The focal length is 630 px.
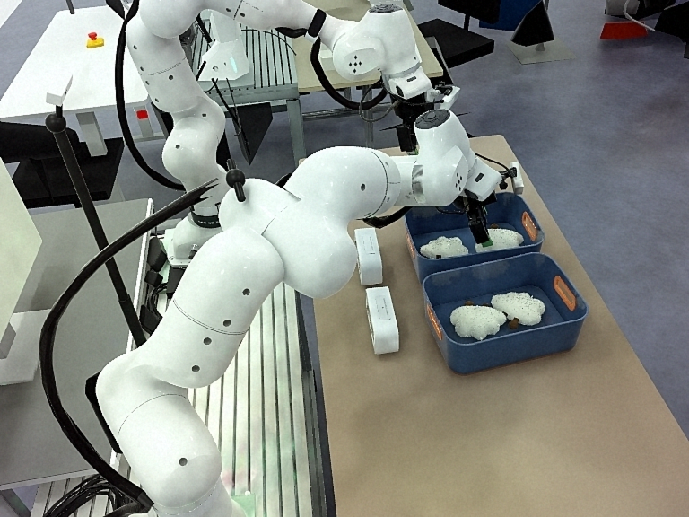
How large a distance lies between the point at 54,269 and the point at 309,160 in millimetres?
1061

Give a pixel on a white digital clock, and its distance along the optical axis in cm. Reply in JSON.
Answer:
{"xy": [371, 251], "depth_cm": 137.5}

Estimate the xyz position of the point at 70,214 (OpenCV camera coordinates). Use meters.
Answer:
(-0.802, -0.127, 1.841)

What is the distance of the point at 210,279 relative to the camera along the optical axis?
0.791m

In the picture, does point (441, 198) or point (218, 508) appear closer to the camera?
point (218, 508)

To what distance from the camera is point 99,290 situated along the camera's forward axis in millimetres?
1582

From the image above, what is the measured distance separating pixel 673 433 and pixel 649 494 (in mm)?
130

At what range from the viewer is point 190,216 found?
5.431 ft

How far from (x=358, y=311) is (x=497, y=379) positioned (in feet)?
1.062

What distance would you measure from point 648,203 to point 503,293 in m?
1.994

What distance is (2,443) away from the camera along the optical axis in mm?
1255

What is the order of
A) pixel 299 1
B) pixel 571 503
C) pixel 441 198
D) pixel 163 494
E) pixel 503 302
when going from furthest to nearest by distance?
pixel 299 1, pixel 503 302, pixel 441 198, pixel 571 503, pixel 163 494

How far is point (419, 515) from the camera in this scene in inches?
39.01

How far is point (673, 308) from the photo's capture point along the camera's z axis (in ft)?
8.046

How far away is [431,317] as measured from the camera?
1.233 metres

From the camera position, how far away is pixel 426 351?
124.2 cm

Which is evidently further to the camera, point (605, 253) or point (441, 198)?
point (605, 253)

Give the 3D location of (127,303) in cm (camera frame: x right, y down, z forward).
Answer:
(-42.6, 8.9, 123.8)

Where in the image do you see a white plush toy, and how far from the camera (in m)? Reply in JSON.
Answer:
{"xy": [476, 325], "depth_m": 1.221}
